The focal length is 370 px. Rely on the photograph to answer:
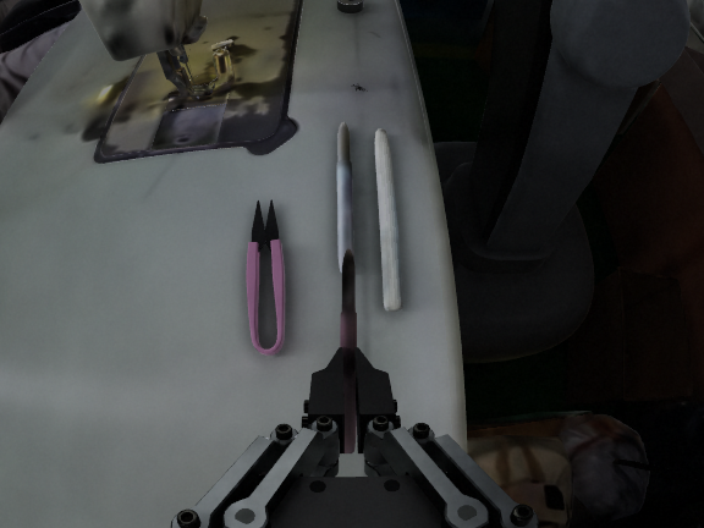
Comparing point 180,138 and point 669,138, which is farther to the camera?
point 669,138

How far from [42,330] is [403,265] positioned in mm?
278

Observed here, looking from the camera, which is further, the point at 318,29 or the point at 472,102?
the point at 472,102

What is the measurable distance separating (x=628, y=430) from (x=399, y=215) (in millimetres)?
685

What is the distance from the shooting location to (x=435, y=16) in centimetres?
156.6

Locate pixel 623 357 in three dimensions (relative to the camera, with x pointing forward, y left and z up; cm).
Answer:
(67.0, -61.5, -20.7)

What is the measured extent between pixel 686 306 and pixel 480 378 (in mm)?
637

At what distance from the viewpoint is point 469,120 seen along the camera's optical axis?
4.202 ft

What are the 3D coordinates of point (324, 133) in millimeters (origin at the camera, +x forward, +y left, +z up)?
(286, 22, 104)

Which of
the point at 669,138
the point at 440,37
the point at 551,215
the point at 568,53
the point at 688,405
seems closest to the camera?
the point at 568,53

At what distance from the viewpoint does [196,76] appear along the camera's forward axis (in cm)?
31.8

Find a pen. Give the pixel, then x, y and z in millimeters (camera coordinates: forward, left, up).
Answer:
[347,191], at (252, 3, 50)

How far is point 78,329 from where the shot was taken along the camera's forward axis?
218 millimetres

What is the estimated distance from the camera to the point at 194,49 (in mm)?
338

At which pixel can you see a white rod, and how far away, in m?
(391, 246), 0.235 m

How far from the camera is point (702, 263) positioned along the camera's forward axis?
675mm

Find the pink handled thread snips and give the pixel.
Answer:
(258, 240)

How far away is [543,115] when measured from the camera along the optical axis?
359mm

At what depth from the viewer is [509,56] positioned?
391 mm

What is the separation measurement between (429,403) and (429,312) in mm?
57
